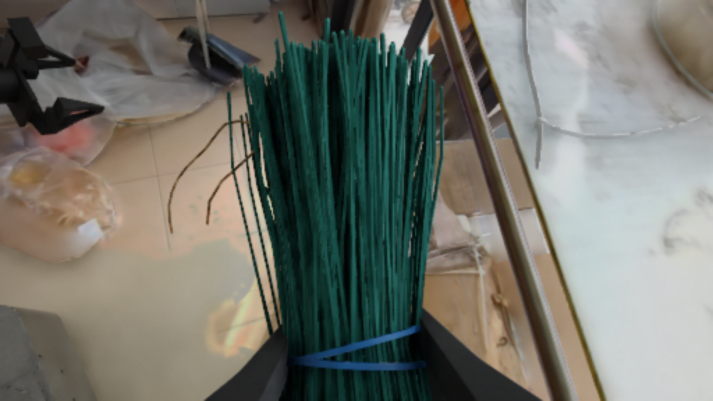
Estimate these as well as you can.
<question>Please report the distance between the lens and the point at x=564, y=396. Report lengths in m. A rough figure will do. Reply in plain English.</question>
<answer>The point at x=564, y=396 sits 0.14 m from the camera.</answer>
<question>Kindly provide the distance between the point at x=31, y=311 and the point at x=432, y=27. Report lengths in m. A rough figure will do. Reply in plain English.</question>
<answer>The 3D distance between the point at x=31, y=311 and the point at x=432, y=27 comes to 1.18 m.</answer>
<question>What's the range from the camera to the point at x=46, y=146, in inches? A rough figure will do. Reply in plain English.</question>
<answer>From the lens, the point at x=46, y=146 is about 46 in away.</answer>
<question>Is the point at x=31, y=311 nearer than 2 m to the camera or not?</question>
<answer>Yes</answer>
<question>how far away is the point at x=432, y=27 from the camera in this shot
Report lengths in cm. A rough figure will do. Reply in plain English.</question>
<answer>The camera sees the point at x=432, y=27 at a depth of 53 cm.</answer>
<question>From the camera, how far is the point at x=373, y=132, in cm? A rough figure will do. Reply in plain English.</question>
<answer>Relative to the camera, the point at x=373, y=132 sits at a depth of 10 cm.</answer>
